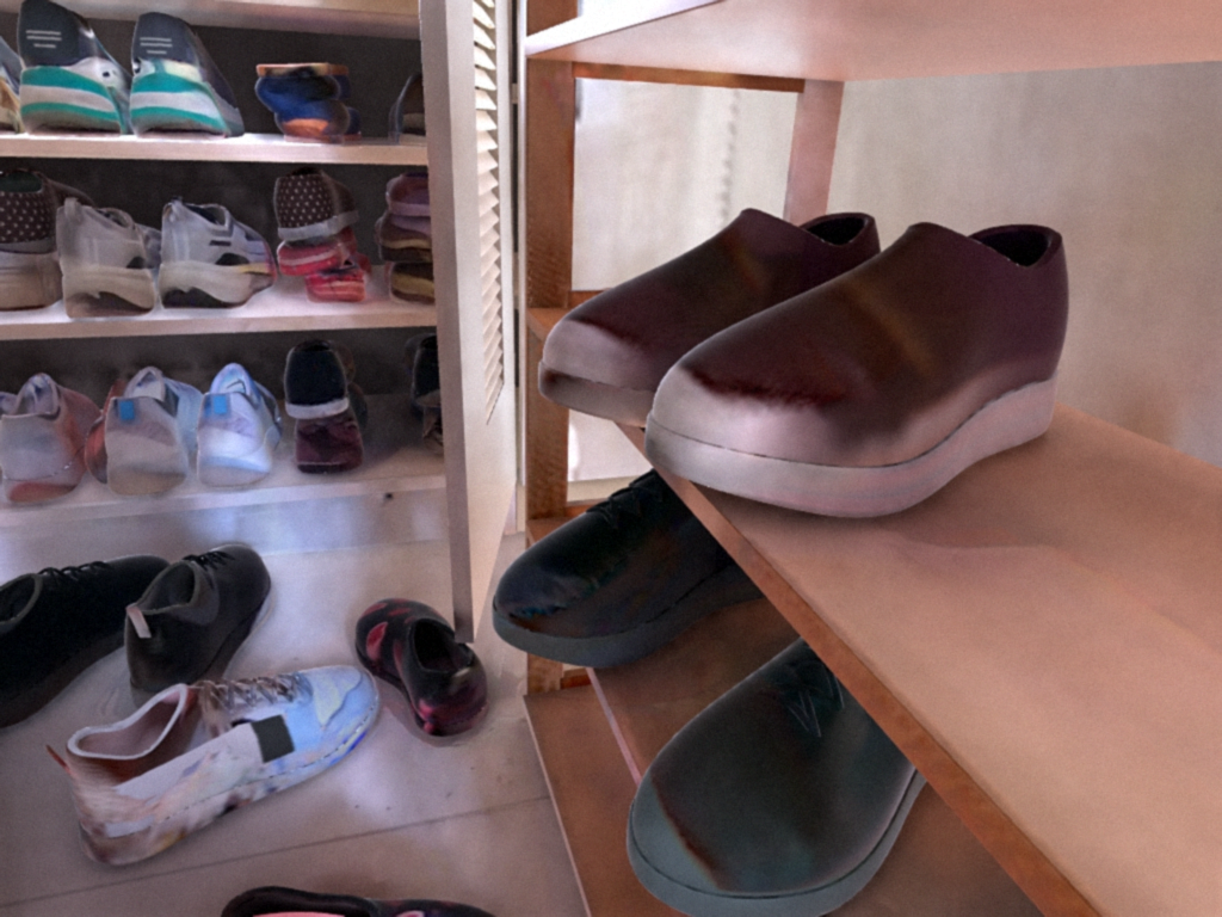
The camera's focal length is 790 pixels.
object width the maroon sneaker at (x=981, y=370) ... 9.2 cm
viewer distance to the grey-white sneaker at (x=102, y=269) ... 85.4 cm
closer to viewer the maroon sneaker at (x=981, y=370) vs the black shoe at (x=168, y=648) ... The maroon sneaker
